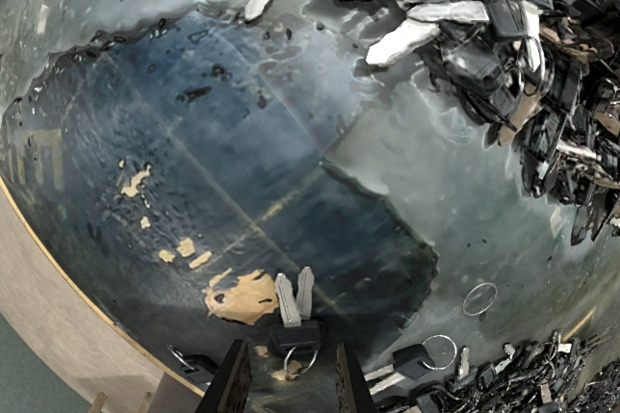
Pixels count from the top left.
distance from fingertips to the surface at column 485, row 365? Use a full sentence.
Measured from the fingertips, the surface at column 485, row 365 is 6.4 inches away.
How far do I need to slide sideways to line up with the surface at column 400, row 405? Use a full sentence.
The arm's lateral step to align the jaws with the surface at column 400, row 405 is 3.0 inches to the right.
Is the surface at column 546, row 403 at a distance of less than 4.8 inches from the tips of the gripper fingers?
No
How far away from the viewer does the surface at column 400, row 405 sit? Use a full sentence.
The surface at column 400, row 405 appears at a camera distance of 6.4 inches.
